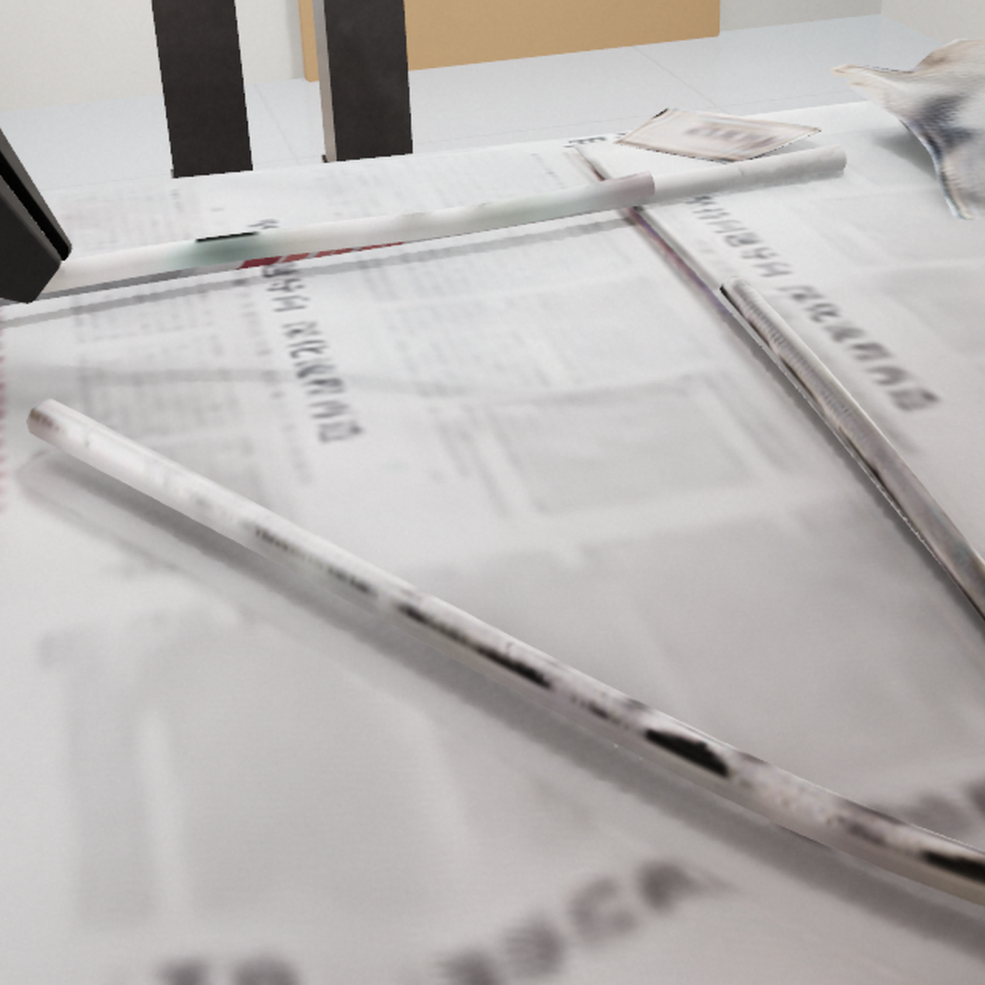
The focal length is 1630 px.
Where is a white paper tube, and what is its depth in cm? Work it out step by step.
Pixel: (129, 269)
Edges: (51, 277), (654, 187)
Size in the image = √((654 − 51)² + (277 − 187)²) = 610 px
Real size ≈ 14.4 cm
Depth = focal length × real size ÷ size in the image = 1630 × 14.4 ÷ 610 = 38.5 cm
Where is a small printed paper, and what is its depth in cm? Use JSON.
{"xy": [664, 131], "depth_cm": 53.7}
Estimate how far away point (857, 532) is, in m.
0.326
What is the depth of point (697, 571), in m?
0.316
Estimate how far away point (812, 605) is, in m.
0.304
